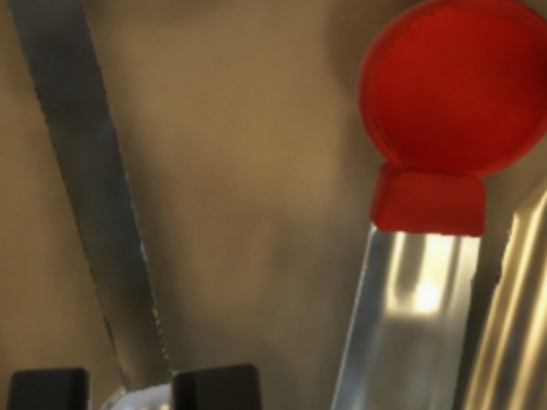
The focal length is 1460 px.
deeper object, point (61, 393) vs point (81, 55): point (81, 55)
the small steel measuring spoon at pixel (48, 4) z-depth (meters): 0.17
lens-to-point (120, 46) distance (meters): 0.18
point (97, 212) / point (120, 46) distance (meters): 0.02
